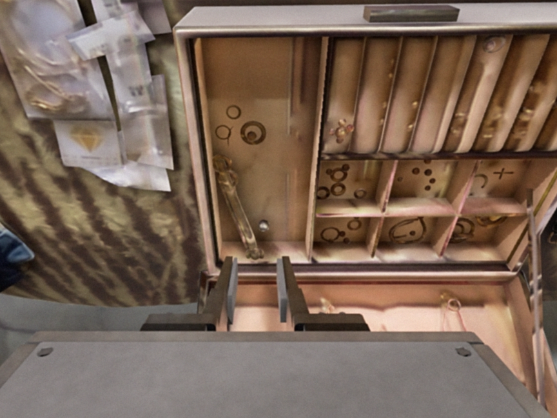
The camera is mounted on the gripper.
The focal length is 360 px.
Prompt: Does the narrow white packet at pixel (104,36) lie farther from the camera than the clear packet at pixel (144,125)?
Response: No.

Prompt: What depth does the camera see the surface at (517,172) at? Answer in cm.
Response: 22.0 cm.

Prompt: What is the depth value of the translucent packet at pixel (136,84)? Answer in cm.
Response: 20.4 cm.

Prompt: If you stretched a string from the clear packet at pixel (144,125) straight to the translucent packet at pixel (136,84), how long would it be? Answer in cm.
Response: 2.6 cm.

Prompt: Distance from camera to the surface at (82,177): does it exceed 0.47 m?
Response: No.

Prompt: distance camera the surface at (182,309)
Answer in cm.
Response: 51.1 cm.

